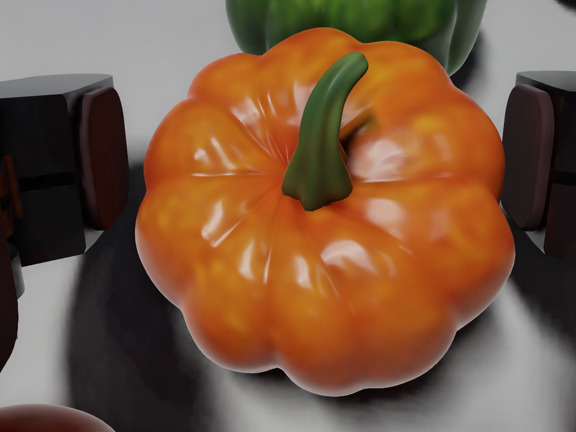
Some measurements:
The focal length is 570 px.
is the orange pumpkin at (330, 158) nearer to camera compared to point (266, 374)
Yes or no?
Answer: yes
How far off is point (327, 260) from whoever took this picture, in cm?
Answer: It's about 9.9 cm away.
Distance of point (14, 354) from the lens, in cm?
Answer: Around 15.2 cm.
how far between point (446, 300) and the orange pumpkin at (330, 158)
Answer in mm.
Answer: I'd say 33 mm.
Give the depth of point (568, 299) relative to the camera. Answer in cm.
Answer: It's 15.5 cm away.
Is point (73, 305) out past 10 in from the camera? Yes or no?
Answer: no
